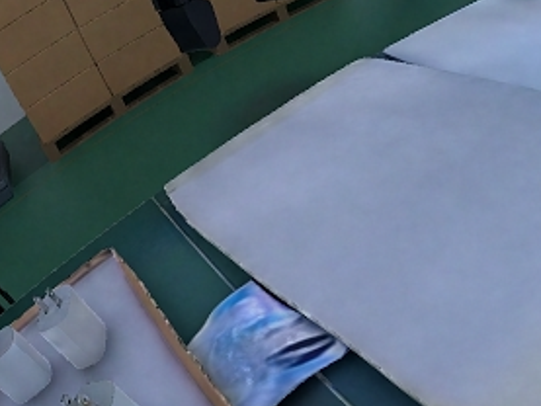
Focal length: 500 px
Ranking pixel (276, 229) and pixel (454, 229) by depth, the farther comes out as pixel (276, 229).
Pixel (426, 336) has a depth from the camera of twenty-six centimetres.
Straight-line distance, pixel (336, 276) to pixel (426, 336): eight centimetres.
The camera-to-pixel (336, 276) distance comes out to thirty-two centimetres.
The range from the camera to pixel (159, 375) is thirty-one centimetres.
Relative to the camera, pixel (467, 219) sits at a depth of thirty-one centimetres.
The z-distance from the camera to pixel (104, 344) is thirty-five centimetres.
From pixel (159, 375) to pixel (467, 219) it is twenty-three centimetres.
